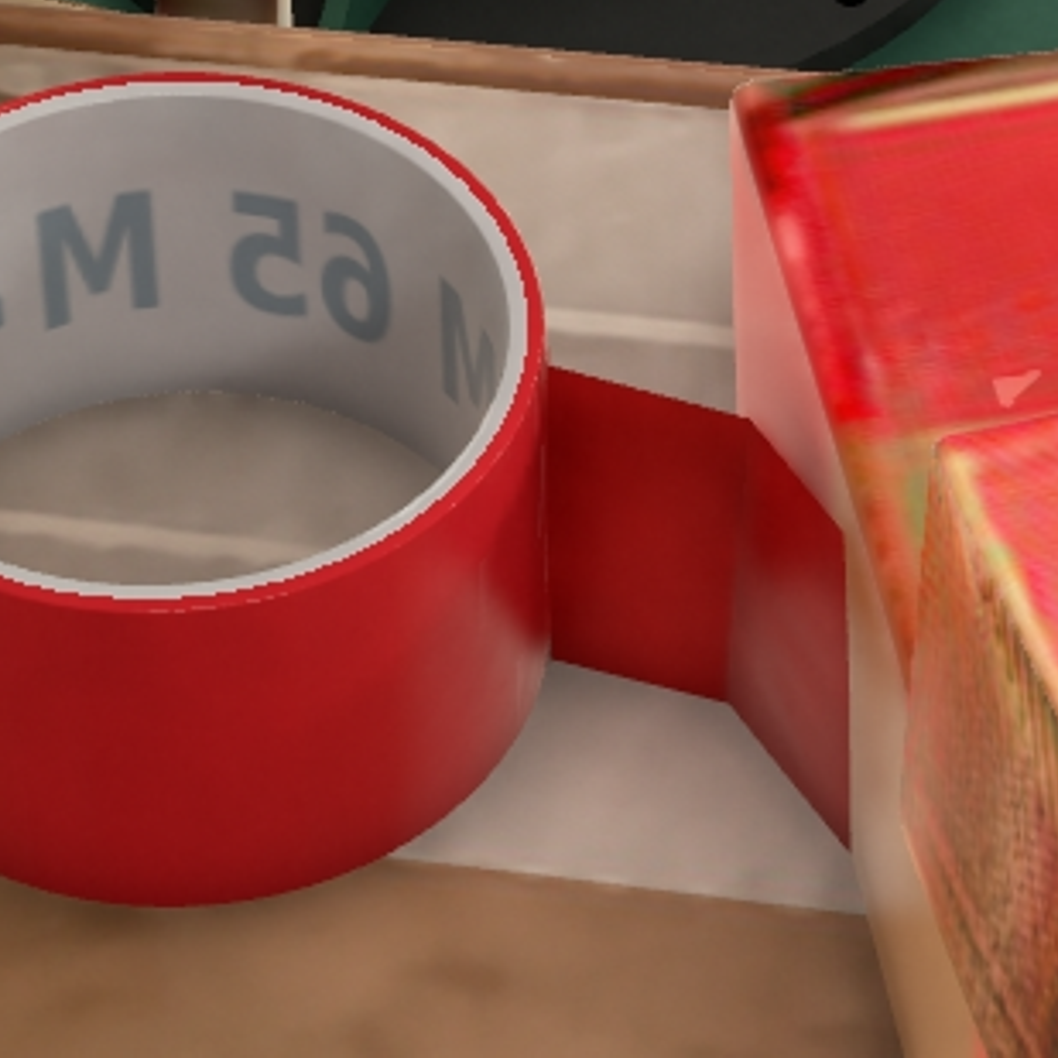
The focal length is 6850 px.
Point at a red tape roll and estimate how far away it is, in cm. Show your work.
Pixel: (241, 775)
Endpoints: (284, 82), (347, 872)
Size in pixels = sqrt((347 - 284)^2 + (872 - 82)^2) = 793 px
True size: about 9.8 cm
Depth = focal length * true size / size in pixels = 6850 * 9.8 / 793 = 84.7 cm
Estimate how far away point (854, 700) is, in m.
0.804
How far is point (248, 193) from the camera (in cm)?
85.0
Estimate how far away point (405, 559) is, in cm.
79.0
